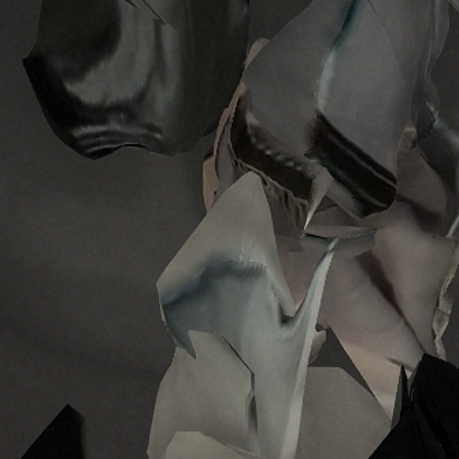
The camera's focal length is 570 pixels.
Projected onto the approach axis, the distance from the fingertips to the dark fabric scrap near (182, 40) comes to 2 inches.
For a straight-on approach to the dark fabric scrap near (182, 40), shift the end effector 0 inches to the left and 3 inches up.
